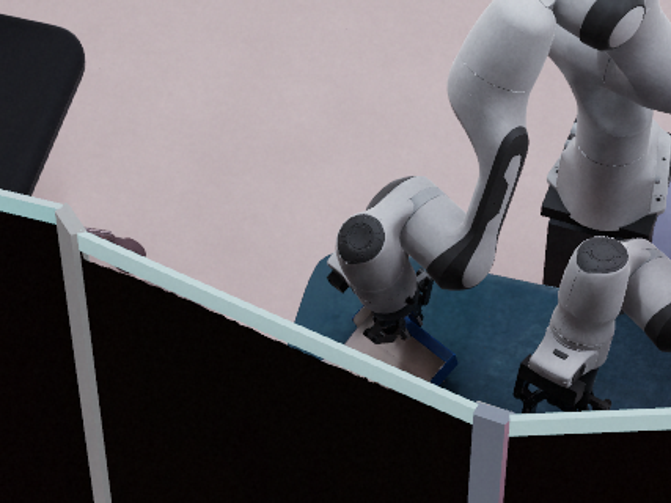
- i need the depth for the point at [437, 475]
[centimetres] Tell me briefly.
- Measured from the camera, the point at [437, 475] is 321 centimetres away.
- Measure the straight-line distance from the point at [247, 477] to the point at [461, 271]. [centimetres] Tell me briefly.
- A string stretched from the point at [247, 477] to the point at [461, 271] would measure 63 centimetres.
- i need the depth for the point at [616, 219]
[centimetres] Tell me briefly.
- Along the camera's viewing axis, the point at [616, 219] is 440 centimetres out.
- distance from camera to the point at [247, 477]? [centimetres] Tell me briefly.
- The distance from the camera to the point at [247, 477] is 342 centimetres.
